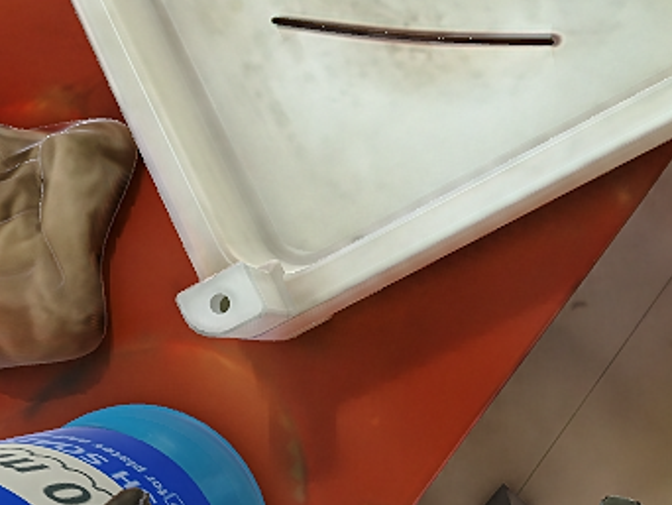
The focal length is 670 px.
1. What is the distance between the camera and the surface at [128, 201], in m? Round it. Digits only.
0.32
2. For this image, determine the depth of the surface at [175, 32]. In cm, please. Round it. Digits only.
31
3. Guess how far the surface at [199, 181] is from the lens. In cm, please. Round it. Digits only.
26
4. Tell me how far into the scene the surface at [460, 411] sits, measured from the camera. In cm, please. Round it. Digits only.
28
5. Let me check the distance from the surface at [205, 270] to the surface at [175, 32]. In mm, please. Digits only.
126
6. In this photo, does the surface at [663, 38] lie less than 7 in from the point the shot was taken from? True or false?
False.
